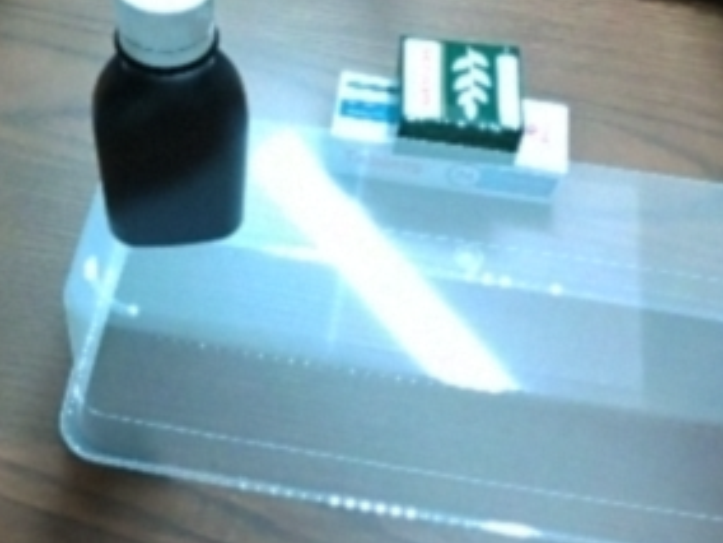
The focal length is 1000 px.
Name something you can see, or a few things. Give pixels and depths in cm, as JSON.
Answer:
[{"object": "dark bottle", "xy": [171, 121], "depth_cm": 31.3}, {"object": "clear plastic container", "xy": [660, 332], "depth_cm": 37.7}]

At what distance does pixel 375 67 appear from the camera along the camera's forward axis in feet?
1.933

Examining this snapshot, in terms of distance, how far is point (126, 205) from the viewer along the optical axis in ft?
1.127

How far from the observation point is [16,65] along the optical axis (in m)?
0.560

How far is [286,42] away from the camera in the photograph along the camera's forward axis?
59.4cm

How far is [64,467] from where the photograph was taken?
42.2 centimetres

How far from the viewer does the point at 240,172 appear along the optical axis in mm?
347

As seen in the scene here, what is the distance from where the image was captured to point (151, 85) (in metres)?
0.303
